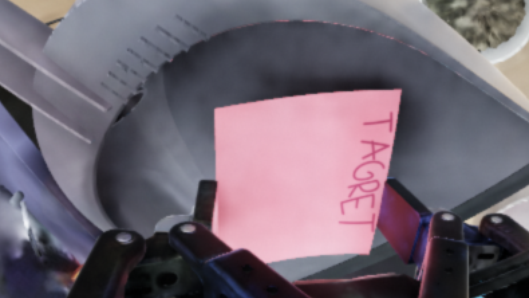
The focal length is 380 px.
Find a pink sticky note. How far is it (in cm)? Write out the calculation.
Position in the image: (318, 183)
Opposite edges: (215, 179), (386, 174)
Apparent span = sqrt((386 - 215)^2 + (179 - 174)^2) = 171 px
Real span ≈ 7.1 cm
Depth = focal length * real span / apparent span = 380 * 7.1 / 171 = 15.8 cm
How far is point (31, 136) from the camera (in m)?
0.864
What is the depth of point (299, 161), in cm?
15.7
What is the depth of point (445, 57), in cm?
9.4
